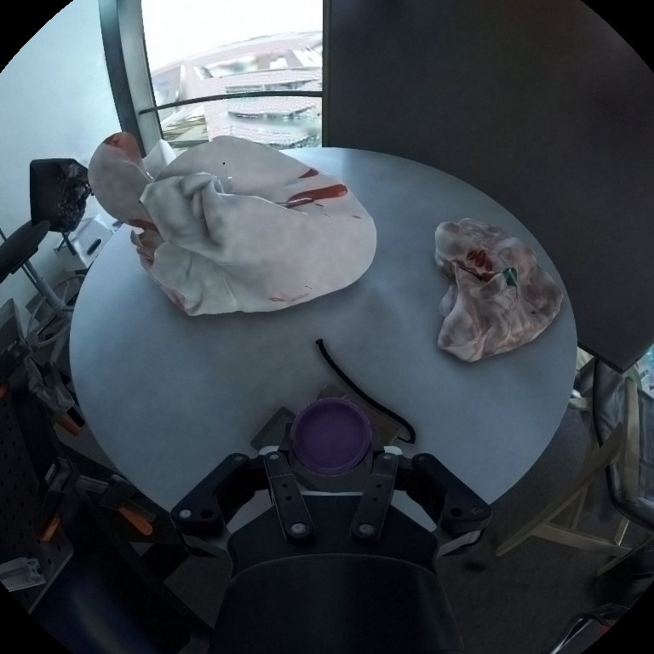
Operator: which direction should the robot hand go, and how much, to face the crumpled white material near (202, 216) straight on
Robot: 0.092m to the left, then 0.155m up
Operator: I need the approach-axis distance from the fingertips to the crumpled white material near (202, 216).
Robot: 0.014m
